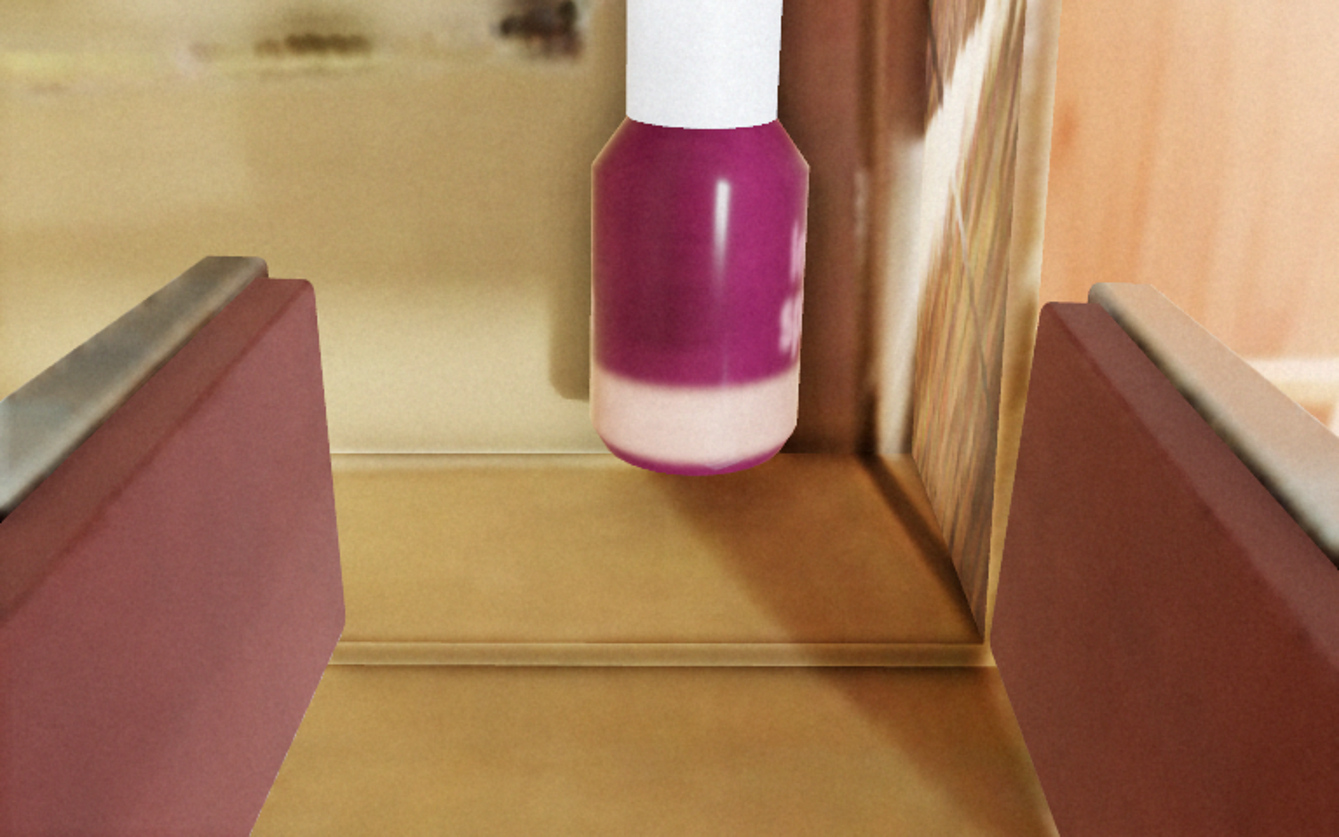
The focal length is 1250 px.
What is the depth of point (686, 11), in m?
0.159
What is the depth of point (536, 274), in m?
0.200
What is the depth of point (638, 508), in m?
0.195
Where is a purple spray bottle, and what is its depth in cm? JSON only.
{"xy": [734, 318], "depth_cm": 17.1}
